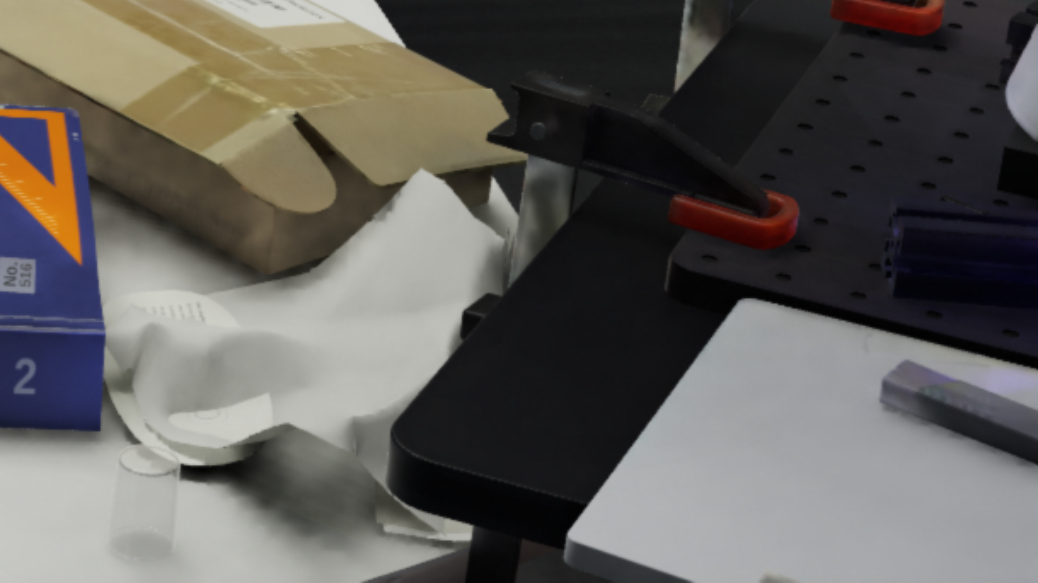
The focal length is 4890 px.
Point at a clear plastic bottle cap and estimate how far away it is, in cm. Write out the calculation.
Position in the image: (142, 520)
Endpoints: (139, 560), (147, 445)
Apparent size = sqrt((147 - 139)^2 + (560 - 445)^2) = 115 px
True size: about 4.0 cm
Distance from the camera = focal length * true size / apparent size = 4890 * 4.0 / 115 = 170.1 cm
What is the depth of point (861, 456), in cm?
149.5
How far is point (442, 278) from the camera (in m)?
1.86
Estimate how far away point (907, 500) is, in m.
1.47
